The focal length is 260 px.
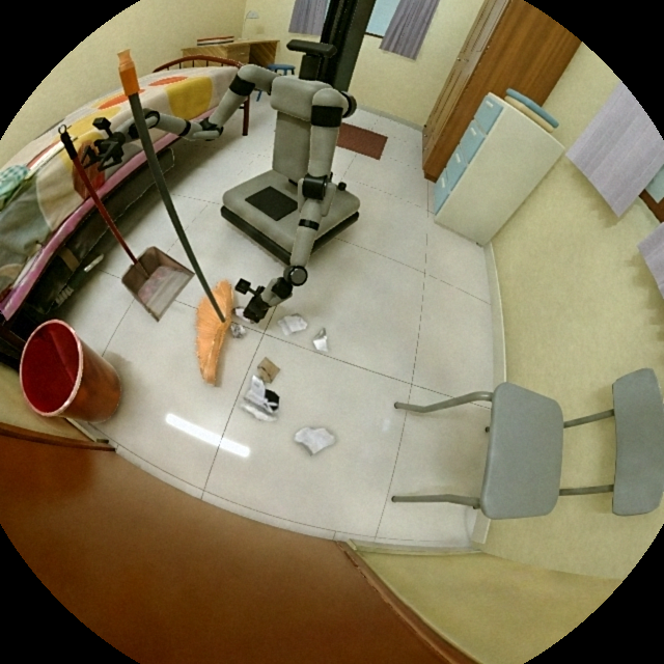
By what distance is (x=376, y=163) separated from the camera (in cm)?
170.6

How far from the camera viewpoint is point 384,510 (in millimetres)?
766

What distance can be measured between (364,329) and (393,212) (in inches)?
33.33

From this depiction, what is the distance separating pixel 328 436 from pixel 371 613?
0.599m

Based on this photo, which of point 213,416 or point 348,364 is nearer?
point 213,416

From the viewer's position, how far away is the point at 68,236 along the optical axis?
0.608m

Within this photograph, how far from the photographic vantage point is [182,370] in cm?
83.1

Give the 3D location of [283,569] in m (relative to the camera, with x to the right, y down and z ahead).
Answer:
(-0.099, 0.488, 0.383)

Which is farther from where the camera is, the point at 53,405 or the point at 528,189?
the point at 528,189

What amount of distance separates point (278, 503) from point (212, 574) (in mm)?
477

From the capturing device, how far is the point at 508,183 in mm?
1062

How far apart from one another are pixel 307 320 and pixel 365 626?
3.128 ft

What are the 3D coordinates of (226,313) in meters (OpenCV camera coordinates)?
(-0.369, -0.064, 0.876)

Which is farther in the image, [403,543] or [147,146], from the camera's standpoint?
[403,543]

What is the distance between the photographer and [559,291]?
0.801 meters

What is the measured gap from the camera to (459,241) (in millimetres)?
1484

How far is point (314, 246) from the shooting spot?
1.049 metres

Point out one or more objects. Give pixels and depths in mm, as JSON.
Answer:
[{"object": "crumpled white paper", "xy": [306, 435], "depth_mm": 833}, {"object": "grey chair", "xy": [523, 412], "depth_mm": 537}, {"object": "orange broom", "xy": [215, 320], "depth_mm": 916}, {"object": "dustpan", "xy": [143, 283], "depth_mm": 927}, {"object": "red bucket", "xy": [61, 388], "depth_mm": 584}]
